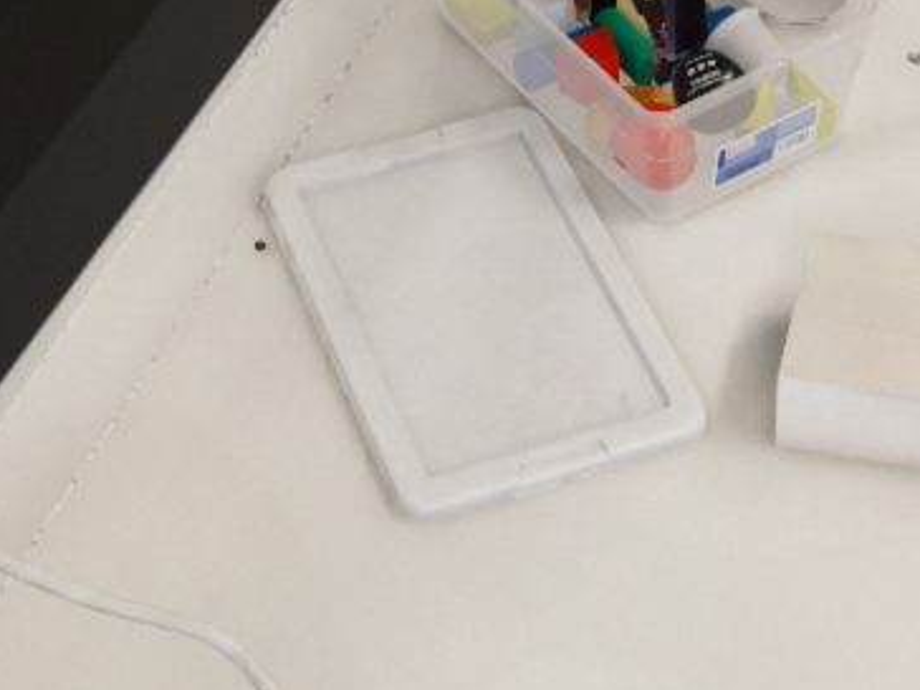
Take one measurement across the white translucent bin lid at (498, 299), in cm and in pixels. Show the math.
True size: about 20.8 cm
Opposite edges: (337, 371), (616, 248)
Apparent size = sqrt((616 - 337)^2 + (371 - 248)^2) = 305 px
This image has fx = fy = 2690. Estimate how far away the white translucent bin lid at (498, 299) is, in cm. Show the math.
Distance = focal length * true size / apparent size = 2690 * 20.8 / 305 = 183.4 cm
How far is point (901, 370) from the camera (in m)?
1.64
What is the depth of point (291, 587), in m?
1.62
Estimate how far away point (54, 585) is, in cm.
143.7
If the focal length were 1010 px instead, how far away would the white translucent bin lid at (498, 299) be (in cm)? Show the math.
Distance = focal length * true size / apparent size = 1010 * 20.8 / 305 = 68.9 cm
